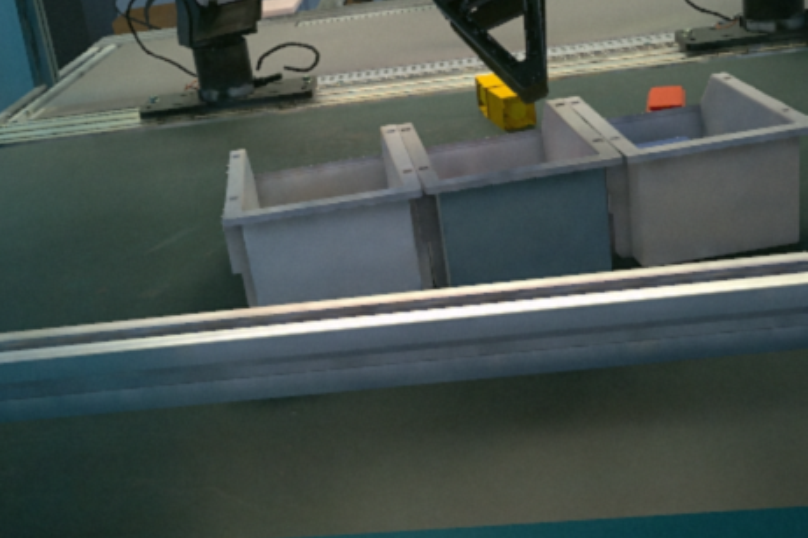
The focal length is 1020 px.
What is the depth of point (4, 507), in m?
0.495
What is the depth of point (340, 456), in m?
0.496
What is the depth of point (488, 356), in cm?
42.4
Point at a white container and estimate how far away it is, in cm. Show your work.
Pixel: (738, 200)
Opposite edges: (606, 182), (799, 151)
Span in pixels = √((799 − 606)² + (182 − 151)²) = 195 px
Real span ≈ 11.6 cm
Depth = focal length × real span ÷ span in pixels = 1020 × 11.6 ÷ 195 = 60.7 cm
